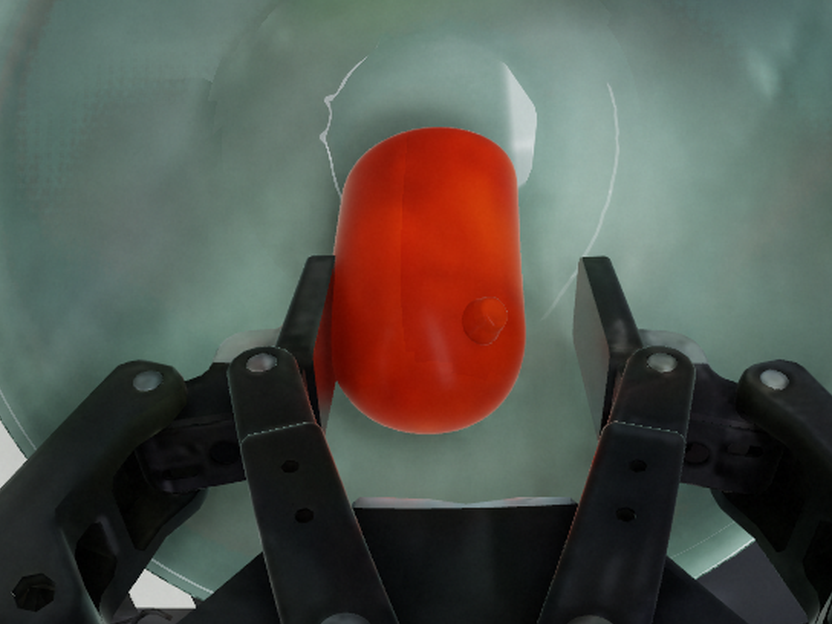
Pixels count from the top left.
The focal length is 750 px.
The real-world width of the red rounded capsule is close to 0.039 m.
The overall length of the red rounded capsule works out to 0.064 m.
